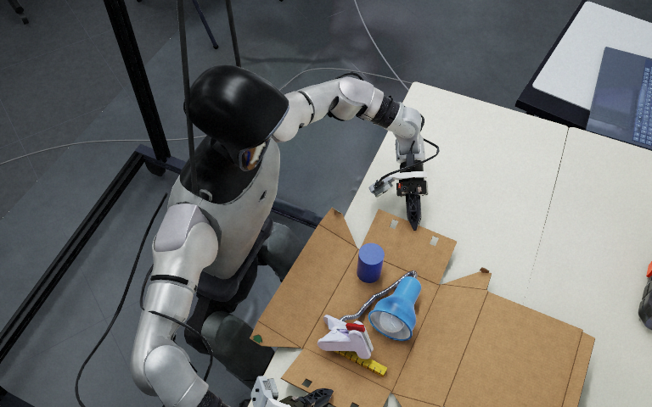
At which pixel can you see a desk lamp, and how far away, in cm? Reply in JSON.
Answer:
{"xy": [386, 312], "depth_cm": 106.9}

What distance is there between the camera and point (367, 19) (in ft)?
9.66

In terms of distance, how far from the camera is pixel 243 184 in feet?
3.09

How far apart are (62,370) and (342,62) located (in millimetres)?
1738

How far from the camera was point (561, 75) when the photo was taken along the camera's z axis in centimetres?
182.8

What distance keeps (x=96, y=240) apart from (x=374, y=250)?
1.37 metres

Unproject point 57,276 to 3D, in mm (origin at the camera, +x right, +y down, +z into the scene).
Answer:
(-891, 243, 1960)

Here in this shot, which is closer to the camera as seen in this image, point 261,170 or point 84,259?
point 261,170

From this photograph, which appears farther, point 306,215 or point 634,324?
point 306,215

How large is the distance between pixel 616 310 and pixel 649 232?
0.23m

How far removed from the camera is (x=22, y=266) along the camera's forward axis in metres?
2.09

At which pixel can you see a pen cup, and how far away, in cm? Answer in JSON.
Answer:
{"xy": [366, 274], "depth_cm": 117.3}

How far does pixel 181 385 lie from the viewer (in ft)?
2.60

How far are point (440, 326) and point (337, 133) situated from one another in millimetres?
1474

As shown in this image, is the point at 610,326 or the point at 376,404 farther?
the point at 610,326

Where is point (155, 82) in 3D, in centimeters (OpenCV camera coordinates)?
(-76.5, -54.4, 265.6)

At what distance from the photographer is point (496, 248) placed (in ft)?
4.13

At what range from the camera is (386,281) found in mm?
1202

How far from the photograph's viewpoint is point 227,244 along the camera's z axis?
3.165 ft
